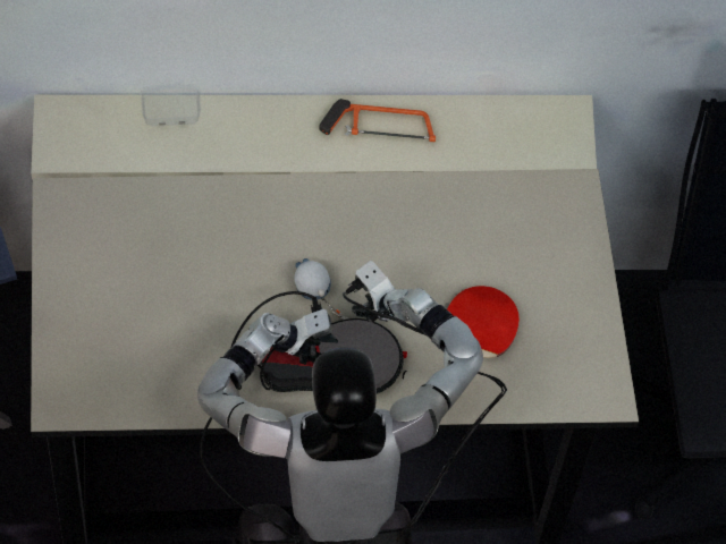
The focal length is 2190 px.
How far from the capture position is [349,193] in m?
4.625

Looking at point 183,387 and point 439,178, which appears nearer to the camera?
point 183,387

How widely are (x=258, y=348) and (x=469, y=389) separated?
1.509 feet

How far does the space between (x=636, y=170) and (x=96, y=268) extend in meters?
1.328

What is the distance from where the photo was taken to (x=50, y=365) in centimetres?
437.4

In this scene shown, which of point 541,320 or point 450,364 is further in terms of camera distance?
point 541,320

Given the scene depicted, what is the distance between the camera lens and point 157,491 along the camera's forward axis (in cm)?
506.7

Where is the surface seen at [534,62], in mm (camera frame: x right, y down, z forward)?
(368, -448, 4687)

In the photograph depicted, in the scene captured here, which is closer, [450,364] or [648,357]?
[450,364]

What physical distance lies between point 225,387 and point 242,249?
0.476 m

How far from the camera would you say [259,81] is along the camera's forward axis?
15.445 ft

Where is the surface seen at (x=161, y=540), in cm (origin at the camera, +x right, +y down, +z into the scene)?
(-45.9, 61.1, 499.0)

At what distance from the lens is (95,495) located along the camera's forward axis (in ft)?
16.578

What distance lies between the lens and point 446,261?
4.552 meters

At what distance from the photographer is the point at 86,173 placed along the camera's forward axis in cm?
461.9

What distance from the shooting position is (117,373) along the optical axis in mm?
4374

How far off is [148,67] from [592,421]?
47.40 inches
